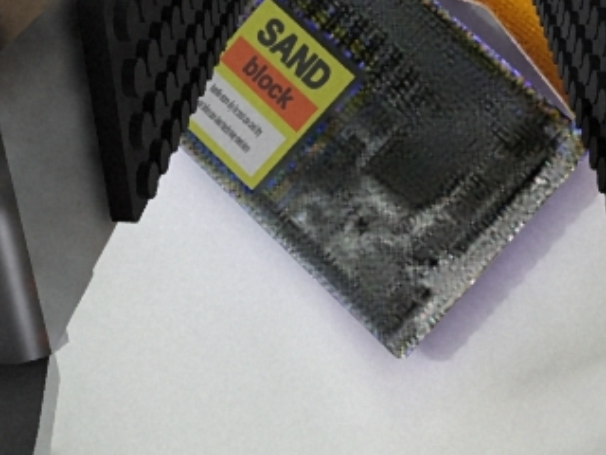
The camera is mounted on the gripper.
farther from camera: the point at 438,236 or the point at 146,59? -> point at 438,236
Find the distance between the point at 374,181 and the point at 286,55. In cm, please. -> 4.8
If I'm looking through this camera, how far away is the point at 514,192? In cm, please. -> 24.3
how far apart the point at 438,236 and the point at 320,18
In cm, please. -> 7.7
